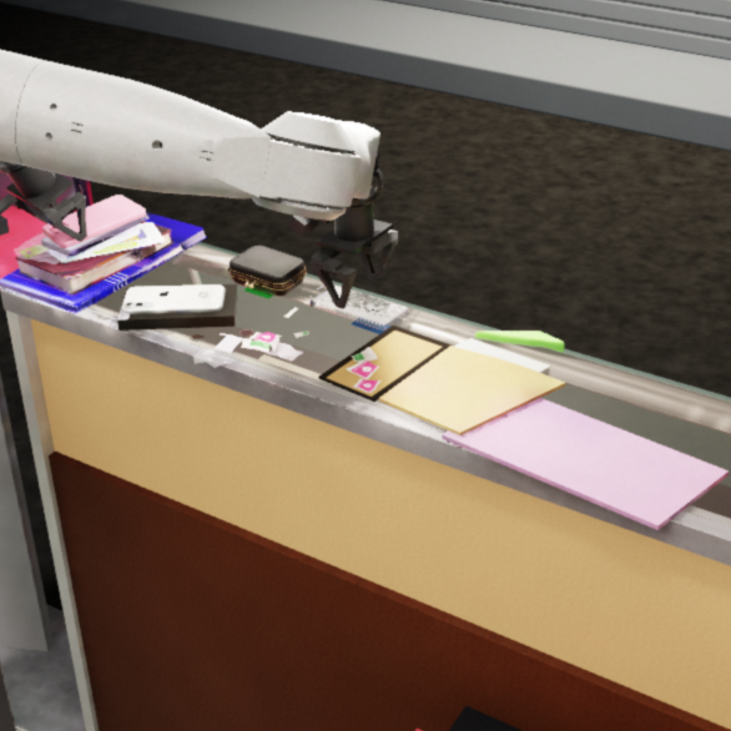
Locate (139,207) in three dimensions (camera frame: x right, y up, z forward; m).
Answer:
(-0.361, 0.252, 2.131)

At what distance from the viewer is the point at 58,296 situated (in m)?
2.04

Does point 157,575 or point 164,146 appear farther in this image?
point 157,575

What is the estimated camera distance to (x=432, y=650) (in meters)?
1.93

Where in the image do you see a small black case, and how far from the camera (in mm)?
(251,272), 2042 mm

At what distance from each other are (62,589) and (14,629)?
576 mm

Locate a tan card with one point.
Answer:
(469, 402)

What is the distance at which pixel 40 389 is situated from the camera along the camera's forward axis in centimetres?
218.8

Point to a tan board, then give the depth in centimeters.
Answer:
[392, 353], 188.8 centimeters

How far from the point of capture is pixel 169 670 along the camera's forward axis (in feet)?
7.71

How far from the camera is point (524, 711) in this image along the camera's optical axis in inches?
73.89

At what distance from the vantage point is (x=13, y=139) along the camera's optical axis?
1388 millimetres

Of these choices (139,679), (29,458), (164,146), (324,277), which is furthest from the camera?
(29,458)

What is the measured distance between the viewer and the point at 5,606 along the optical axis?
113.26 inches

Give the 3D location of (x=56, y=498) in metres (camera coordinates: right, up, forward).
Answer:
(-0.530, -0.228, 2.296)

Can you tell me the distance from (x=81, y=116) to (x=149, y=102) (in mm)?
70

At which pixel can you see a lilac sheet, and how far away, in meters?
[571,440], 1.688 meters

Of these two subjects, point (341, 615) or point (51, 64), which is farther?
point (341, 615)

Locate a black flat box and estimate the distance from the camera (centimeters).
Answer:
[125,319], 195.6 centimeters

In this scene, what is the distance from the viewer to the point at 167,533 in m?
2.16

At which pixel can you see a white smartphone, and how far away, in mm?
[146,296], 1998 mm

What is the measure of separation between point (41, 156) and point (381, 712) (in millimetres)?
1073

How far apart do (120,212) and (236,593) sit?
2.078 ft
